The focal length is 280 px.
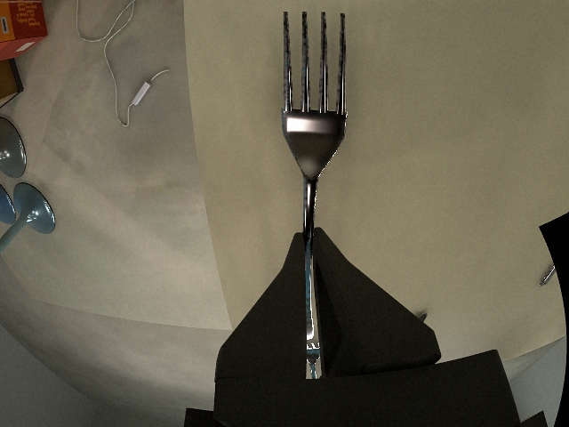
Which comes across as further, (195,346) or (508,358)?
(195,346)

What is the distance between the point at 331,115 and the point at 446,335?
295 millimetres

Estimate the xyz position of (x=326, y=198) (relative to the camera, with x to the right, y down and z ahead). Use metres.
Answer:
(0.024, -0.008, 0.155)

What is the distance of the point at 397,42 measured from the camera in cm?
10.5

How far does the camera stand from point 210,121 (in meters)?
0.128

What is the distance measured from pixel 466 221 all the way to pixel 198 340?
6.030ft

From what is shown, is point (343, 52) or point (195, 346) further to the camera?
point (195, 346)

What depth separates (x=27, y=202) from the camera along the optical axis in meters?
0.960

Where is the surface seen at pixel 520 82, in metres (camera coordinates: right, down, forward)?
(0.136, -0.075, 0.108)

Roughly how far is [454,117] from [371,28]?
6.5cm

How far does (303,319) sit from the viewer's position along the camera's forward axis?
0.066 meters

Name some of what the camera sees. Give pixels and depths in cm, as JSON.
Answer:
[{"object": "bar stool", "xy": [40, 220], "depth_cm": 102.8}]

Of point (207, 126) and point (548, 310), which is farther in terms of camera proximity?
point (548, 310)

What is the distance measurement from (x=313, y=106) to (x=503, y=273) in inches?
9.19

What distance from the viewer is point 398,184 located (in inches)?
5.88

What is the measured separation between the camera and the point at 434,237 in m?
0.174

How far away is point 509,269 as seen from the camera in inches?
7.86

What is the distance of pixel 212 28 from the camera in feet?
0.335
